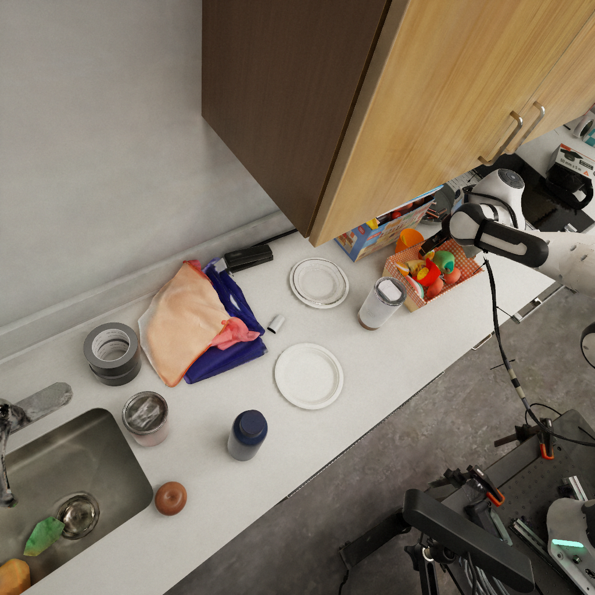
farther from viewpoint the cabinet door @ <430, 130> vs the white plate @ <322, 380> = white plate
range delta the peach cloth @ <190, 311> minus pixel <425, 18> (m) = 0.642
proximity winner the dark grey tape rolls @ <125, 331> vs pixel <379, 68> = pixel <379, 68>
viewer distance to pixel <278, 50> (m) = 0.536
estimated 3D distance, the peach cloth @ <190, 311> to the white plate @ <322, 380> (m) = 0.383
pixel <434, 96>/pixel <462, 480> farther from lens = pixel <462, 480>
pixel <167, 459> distance from viewpoint (m) = 0.930
